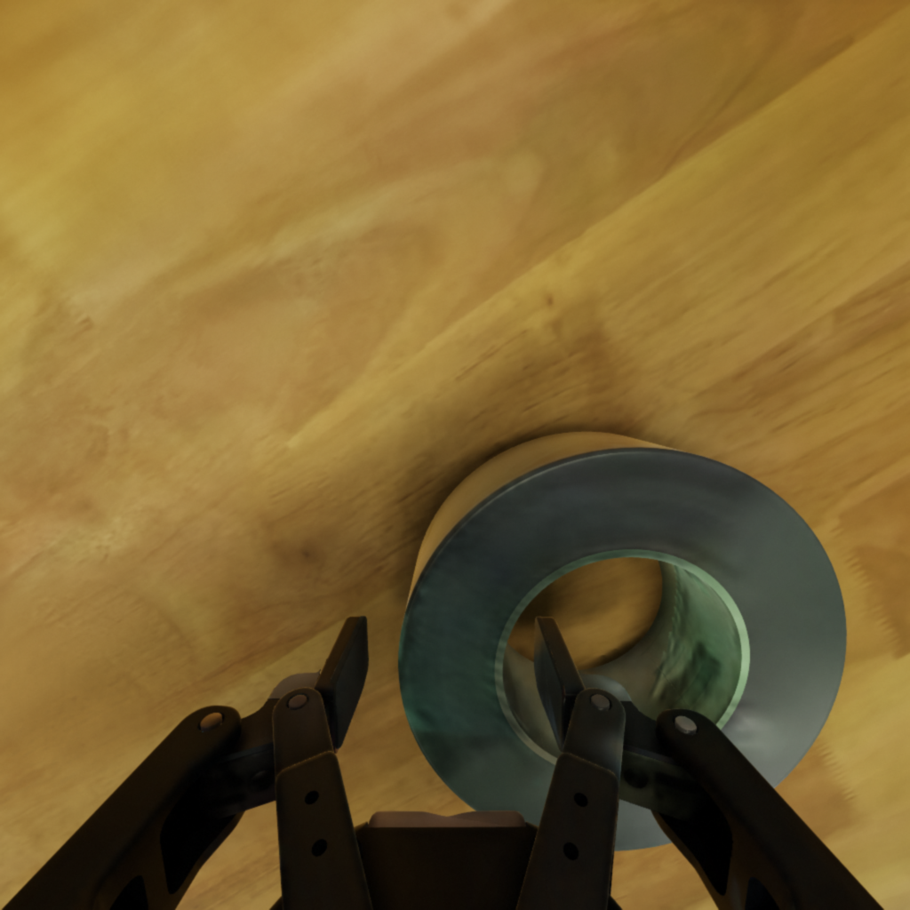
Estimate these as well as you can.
Operator: Can you tell me the distance from the gripper's fingers to the spot at <148, 424>? A rough figure will do. Tell me briefly.
Robot: It measures 6 inches.
Operator: What planar move lines the claw up with the spot at <232, 33>, no forward motion? A rough figure will do. Tell me briefly.
Robot: That's 3 inches to the left and 8 inches up.
Operator: Give the vertical distance between the gripper's pointing direction and the spot at <839, 774> in the hand-mounted camera view. A rough figure will do. Tell me briefly.
Robot: Approximately 3 inches down.
Operator: distance left right from fingers to the spot at <839, 774>? A rough figure will do. Tell me briefly.
Robot: Roughly 7 inches to the right for the spot at <839, 774>.
